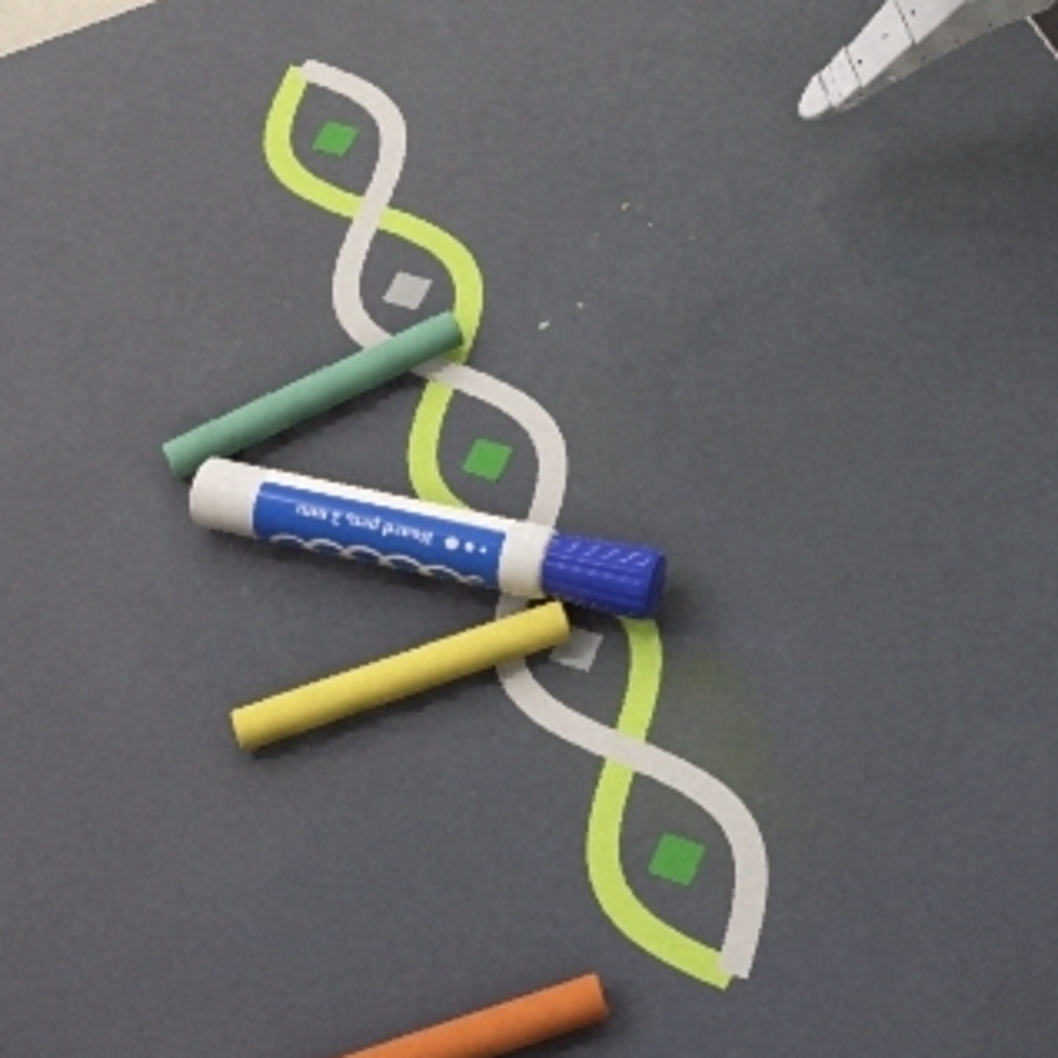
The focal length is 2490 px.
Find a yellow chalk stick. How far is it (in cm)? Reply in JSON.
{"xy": [324, 706], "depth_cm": 57.6}
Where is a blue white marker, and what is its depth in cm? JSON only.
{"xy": [261, 510], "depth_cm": 60.1}
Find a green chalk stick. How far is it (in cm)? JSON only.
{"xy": [261, 427], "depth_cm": 62.6}
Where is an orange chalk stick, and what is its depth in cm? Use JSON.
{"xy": [464, 1036], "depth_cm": 52.4}
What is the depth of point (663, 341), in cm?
64.1
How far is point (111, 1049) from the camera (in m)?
0.539
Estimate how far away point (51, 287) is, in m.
0.668
